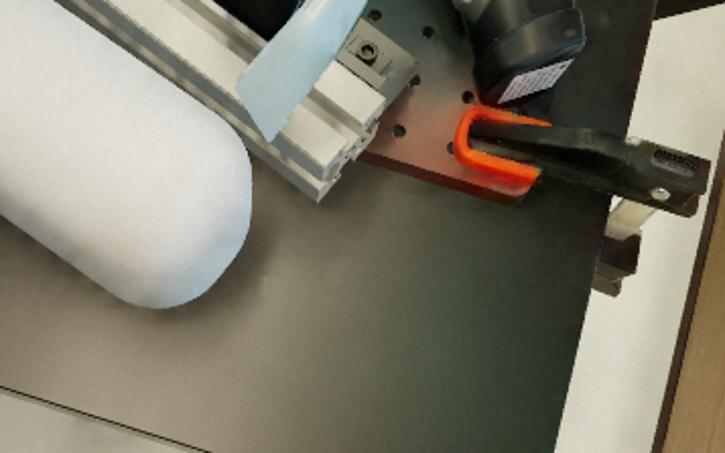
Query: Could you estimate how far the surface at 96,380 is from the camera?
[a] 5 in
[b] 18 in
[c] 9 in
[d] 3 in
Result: [b] 18 in
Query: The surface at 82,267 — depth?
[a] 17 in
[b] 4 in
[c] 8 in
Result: [a] 17 in
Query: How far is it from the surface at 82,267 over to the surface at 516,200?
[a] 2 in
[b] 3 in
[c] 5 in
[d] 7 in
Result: [d] 7 in
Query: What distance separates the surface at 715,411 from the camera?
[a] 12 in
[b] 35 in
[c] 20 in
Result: [c] 20 in
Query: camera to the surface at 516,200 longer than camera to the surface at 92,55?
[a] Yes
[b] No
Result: [a] Yes
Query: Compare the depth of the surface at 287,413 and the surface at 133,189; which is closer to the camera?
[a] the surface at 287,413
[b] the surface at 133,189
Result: [b] the surface at 133,189
